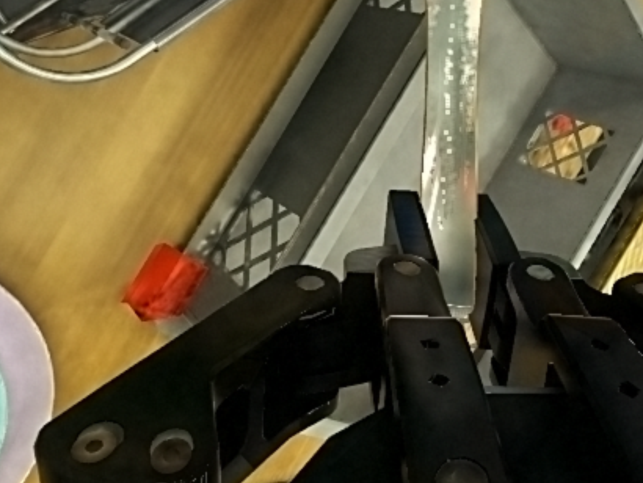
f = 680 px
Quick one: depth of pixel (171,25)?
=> Around 29.2 centimetres.
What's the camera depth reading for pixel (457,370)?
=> The camera is 9.4 centimetres from pixel (457,370).
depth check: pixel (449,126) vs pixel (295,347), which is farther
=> It would be pixel (449,126).
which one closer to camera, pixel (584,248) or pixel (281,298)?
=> I'd say pixel (281,298).
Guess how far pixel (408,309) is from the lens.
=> 11.3 centimetres from the camera.
